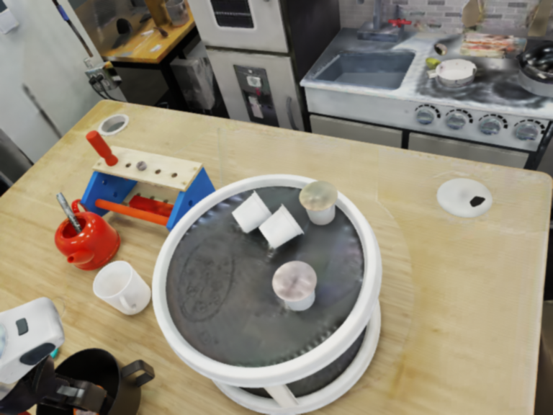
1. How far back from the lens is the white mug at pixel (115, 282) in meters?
0.713 m
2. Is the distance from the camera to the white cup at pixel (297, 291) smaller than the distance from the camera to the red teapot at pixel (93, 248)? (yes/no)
yes
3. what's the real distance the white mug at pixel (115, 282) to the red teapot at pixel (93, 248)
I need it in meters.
0.094 m
